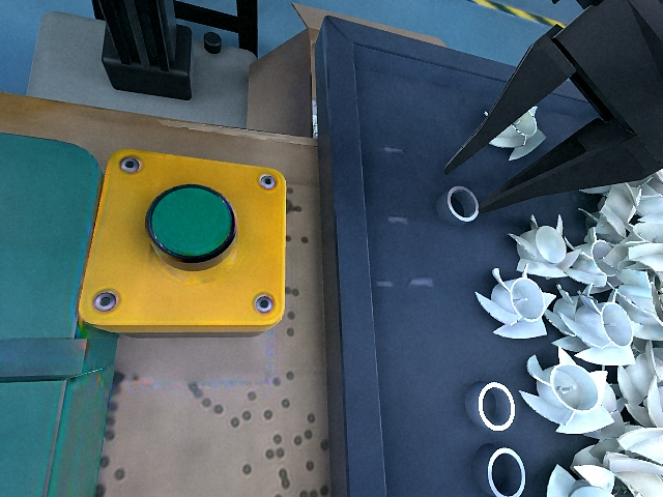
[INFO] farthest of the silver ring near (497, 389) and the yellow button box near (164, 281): the silver ring
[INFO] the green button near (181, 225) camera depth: 11 centimeters
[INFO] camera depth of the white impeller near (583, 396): 19 centimeters
